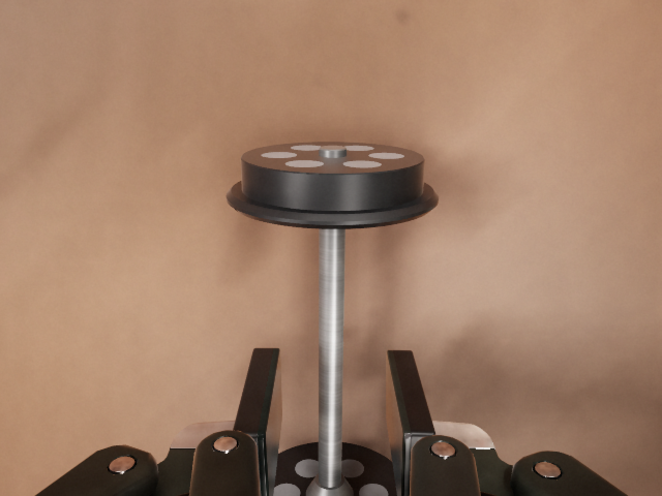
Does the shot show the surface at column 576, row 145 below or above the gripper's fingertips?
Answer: above
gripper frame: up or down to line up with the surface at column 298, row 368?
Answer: down
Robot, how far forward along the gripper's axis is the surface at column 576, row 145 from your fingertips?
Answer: 3.8 centimeters
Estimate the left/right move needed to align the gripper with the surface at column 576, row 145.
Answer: right by 7.2 centimeters
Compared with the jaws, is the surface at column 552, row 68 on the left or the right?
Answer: right
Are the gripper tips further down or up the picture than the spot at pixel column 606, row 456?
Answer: up
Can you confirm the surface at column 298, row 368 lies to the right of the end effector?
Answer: no
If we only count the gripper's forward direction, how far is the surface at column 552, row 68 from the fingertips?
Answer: 3.8 centimeters
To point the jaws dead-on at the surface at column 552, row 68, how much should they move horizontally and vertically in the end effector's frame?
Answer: right by 6.3 centimeters / up by 8.0 centimeters
